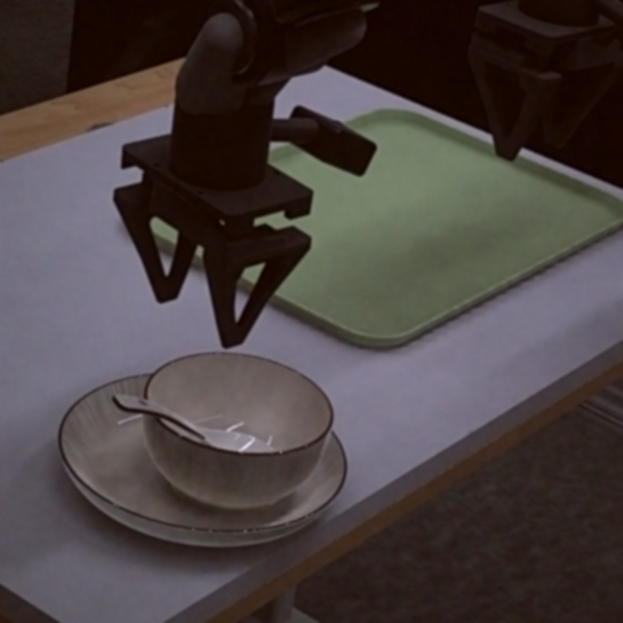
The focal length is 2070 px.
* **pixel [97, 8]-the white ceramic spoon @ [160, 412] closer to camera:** The white ceramic spoon @ [160, 412]
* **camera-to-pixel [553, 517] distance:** 2.5 m
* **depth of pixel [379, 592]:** 2.3 m
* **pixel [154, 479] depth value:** 1.3 m
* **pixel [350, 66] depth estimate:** 3.1 m
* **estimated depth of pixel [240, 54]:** 1.1 m
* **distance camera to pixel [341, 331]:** 1.5 m
